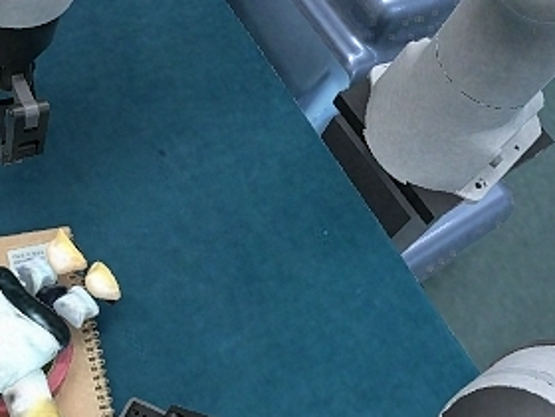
Depth estimate for point (113, 203), please.

805 millimetres

Point (58, 358) and point (169, 278): which one is nearer to the camera?

point (58, 358)

In this picture, how far from the camera is point (12, 330)?

629 millimetres

the depth at point (90, 370)?

723 millimetres

From this vantage point, how far off is point (357, 173)?

945 millimetres

Distance of point (492, 134) from camera < 590 millimetres? (Y/N)

N

